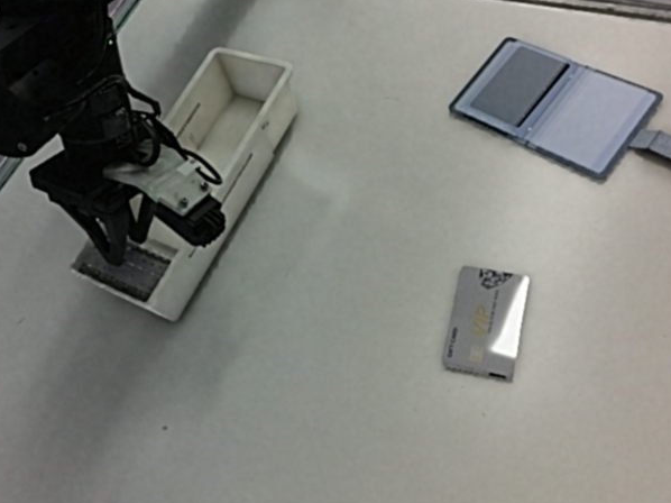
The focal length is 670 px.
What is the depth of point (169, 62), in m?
0.80
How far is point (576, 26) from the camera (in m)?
0.66
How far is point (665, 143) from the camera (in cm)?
56.2
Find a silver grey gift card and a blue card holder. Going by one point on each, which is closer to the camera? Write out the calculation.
Silver grey gift card: pixel (478, 312), depth ≈ 54.1 cm
Blue card holder: pixel (496, 93), depth ≈ 63.3 cm
Depths: 54.1 < 63.3
Closer to the camera: silver grey gift card
